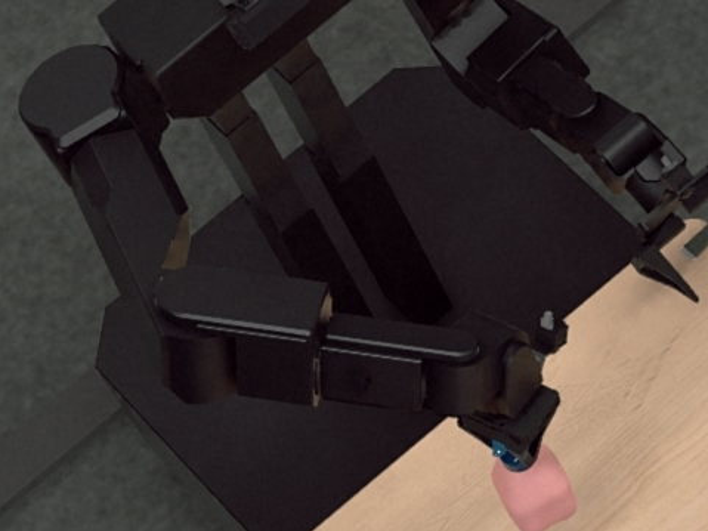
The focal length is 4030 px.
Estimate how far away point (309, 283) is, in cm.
393.3
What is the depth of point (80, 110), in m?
4.151
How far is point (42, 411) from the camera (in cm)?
533.1
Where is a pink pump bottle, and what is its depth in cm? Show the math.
Location: (541, 508)
Opposite edges: (499, 495), (561, 464)
Size in pixels = sqrt((561 - 499)^2 + (495 - 464)^2) = 69 px
Actual size ≈ 7.1 cm
Depth = focal length * actual size / size in pixels = 4030 * 7.1 / 69 = 414.7 cm
